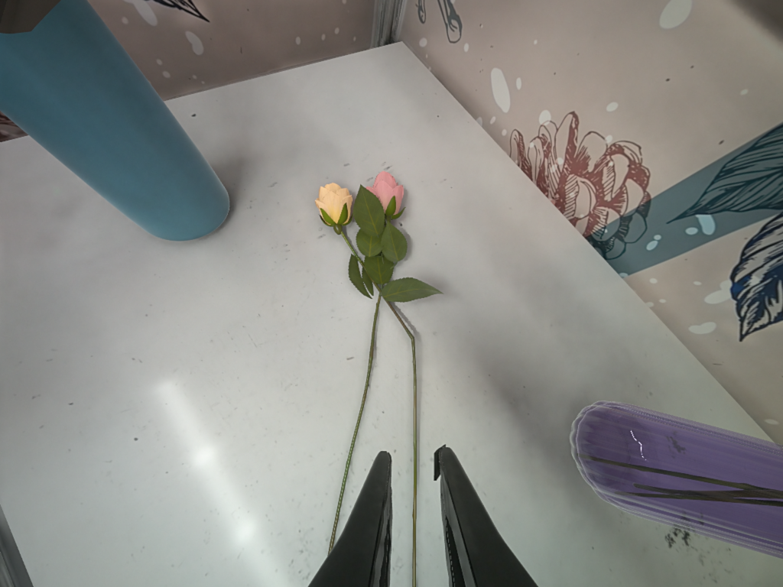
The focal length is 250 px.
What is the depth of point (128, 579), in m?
0.197
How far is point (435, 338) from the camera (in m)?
0.306
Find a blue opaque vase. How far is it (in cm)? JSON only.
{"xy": [86, 117], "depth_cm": 15.8}
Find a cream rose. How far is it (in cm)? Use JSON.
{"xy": [332, 194], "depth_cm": 29.9}
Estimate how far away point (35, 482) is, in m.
0.204
